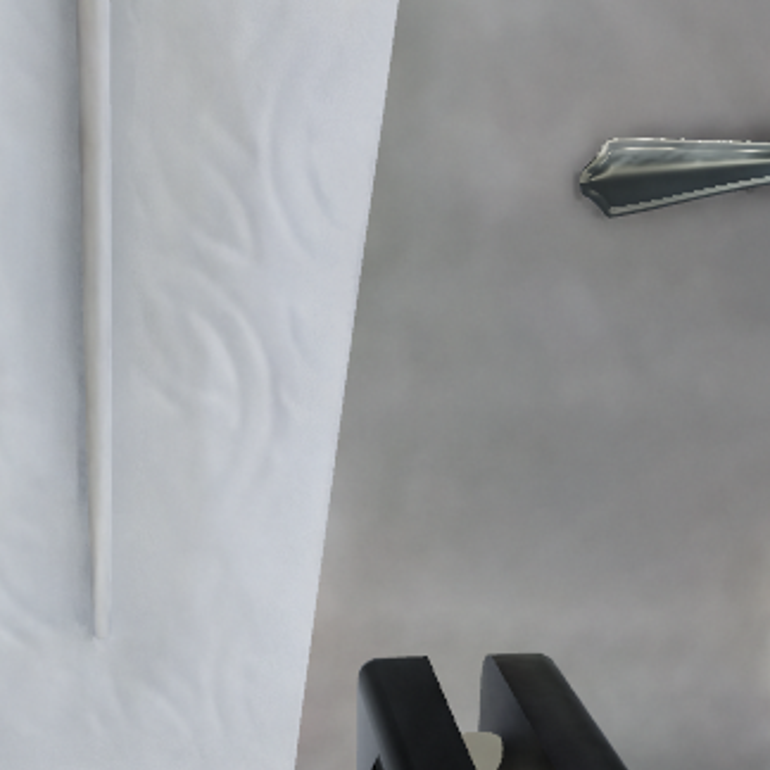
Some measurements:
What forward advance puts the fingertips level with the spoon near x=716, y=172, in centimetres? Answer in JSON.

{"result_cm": 30.2}

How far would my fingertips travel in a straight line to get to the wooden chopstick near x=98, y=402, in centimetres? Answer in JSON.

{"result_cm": 13.9}

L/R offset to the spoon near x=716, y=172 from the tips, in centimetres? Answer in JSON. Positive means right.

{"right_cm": 13.4}

